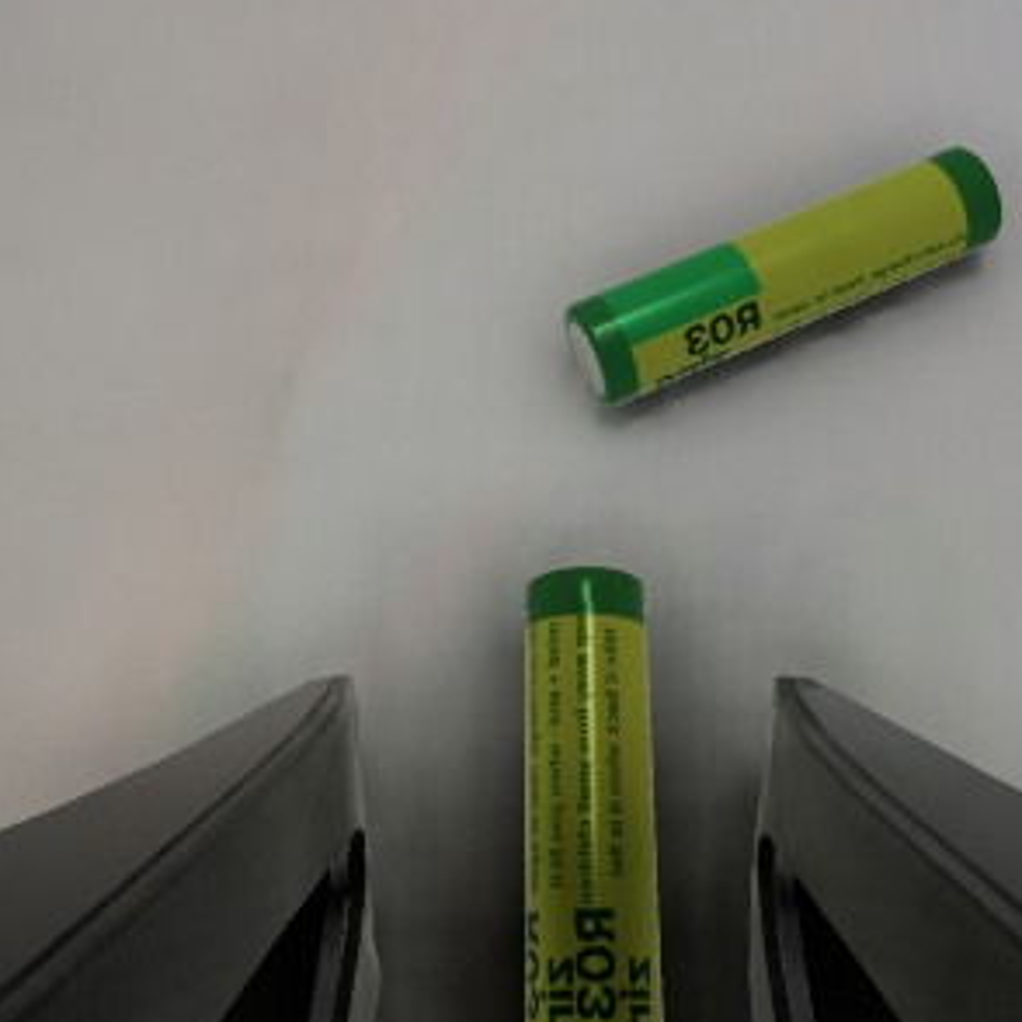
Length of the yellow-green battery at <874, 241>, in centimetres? About 4 cm
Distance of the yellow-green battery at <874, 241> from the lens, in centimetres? About 12 cm
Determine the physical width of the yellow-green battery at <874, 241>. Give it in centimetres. About 1 cm
